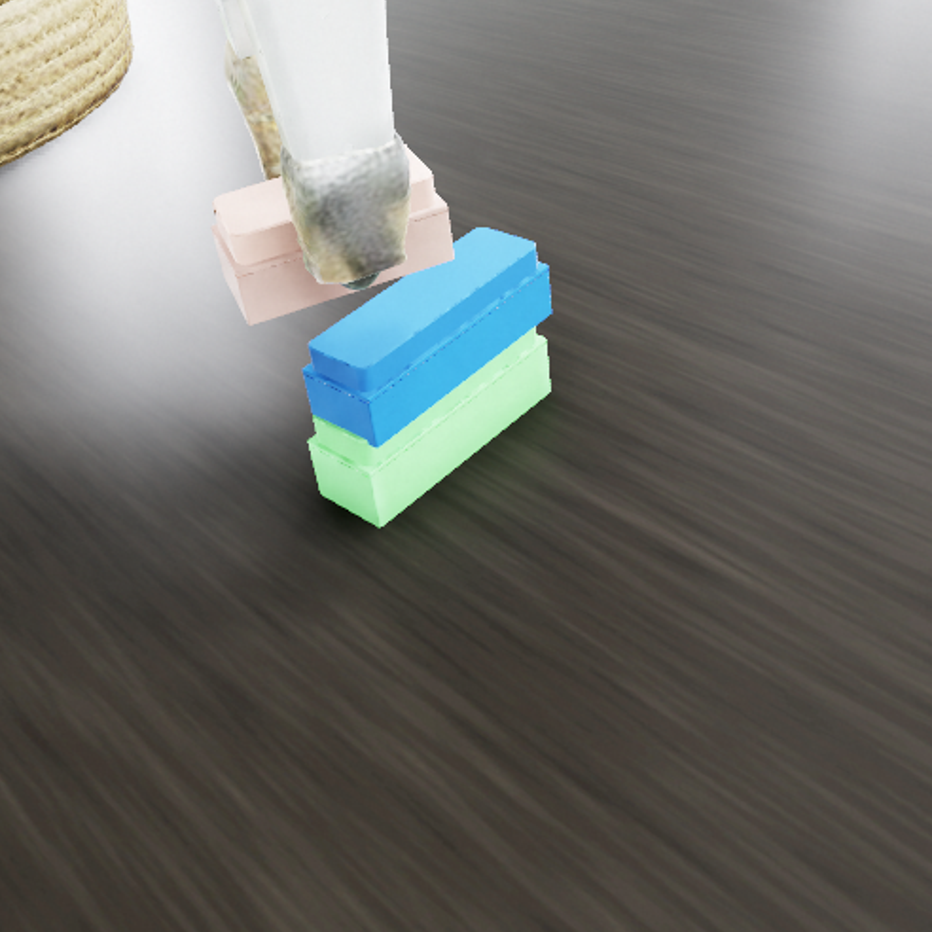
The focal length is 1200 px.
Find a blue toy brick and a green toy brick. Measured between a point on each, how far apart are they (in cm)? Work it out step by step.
Blue toy brick: at (429, 338), depth ≈ 23.8 cm
Green toy brick: at (483, 413), depth ≈ 25.9 cm
Offset across the image ≈ 2.0 cm
Depth offset = 25.9 - 23.8 = 2.1 cm
Total distance = sqrt(offset across the image^2 + depth offset^2) = sqrt(2.0^2 + 2.1^2) = 2.9 cm
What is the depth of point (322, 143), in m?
0.171
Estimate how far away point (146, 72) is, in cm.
48.9
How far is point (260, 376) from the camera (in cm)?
30.0
